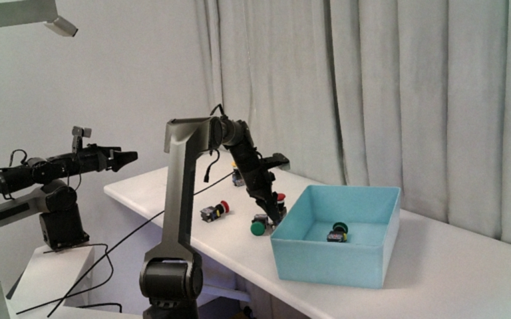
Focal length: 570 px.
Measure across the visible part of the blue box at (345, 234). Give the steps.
Real span ~ 27.1 cm
Edges: (276, 227), (395, 239)
Apparent span = sqrt((395 - 276)**2 + (239 - 227)**2) = 120 px
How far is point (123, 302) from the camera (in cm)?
207.4
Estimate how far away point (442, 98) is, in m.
1.326
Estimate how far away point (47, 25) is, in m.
1.059
